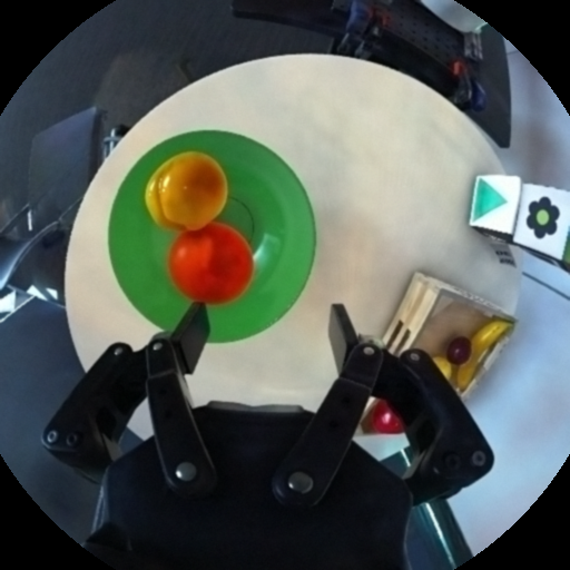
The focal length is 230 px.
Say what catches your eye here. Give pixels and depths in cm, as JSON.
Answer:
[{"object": "dark purple plum toy", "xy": [457, 347], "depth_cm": 29.1}, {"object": "patterned toy cube", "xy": [530, 229], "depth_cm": 14.3}, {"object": "red-orange fruit toy", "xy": [217, 265], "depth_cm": 15.7}, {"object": "yellow fruit toy", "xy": [193, 183], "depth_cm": 12.1}, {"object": "yellow banana toy", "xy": [483, 338], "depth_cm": 29.7}]

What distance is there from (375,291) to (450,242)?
134 millimetres

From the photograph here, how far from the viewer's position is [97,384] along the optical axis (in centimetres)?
5.8

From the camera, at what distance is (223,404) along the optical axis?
0.208ft

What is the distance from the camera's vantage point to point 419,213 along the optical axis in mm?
234

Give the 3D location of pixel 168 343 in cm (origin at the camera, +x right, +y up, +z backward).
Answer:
(-4.8, -2.4, -8.4)

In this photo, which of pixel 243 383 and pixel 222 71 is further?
pixel 243 383

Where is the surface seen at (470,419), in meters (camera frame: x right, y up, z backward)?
(0.058, -0.042, -0.046)

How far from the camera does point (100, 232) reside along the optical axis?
201 mm

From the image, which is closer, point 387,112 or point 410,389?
point 410,389

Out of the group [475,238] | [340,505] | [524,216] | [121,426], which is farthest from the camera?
[475,238]

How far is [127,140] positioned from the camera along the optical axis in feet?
0.55

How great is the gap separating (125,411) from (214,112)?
0.24m

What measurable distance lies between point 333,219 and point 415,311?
0.15 metres

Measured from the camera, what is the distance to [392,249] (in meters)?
0.25

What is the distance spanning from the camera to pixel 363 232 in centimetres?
23.7

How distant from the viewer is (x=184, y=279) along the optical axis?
15.9 centimetres

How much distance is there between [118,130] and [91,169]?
68.3cm
